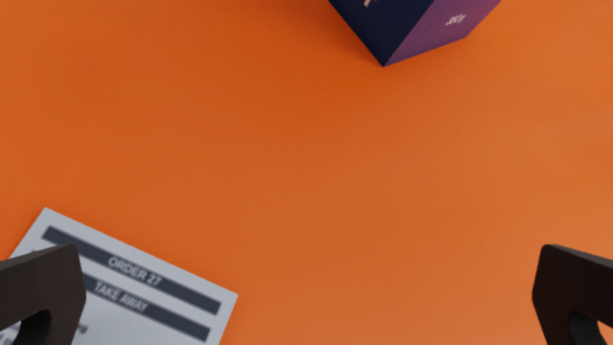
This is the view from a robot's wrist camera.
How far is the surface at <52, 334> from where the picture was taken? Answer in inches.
3.8 in
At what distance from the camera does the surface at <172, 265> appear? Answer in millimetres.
202 mm
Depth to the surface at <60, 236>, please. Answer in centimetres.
18.9 cm
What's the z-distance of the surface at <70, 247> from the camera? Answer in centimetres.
10.5 cm
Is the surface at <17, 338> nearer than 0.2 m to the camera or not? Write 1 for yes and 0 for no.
1
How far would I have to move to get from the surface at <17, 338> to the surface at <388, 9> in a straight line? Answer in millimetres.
270 mm
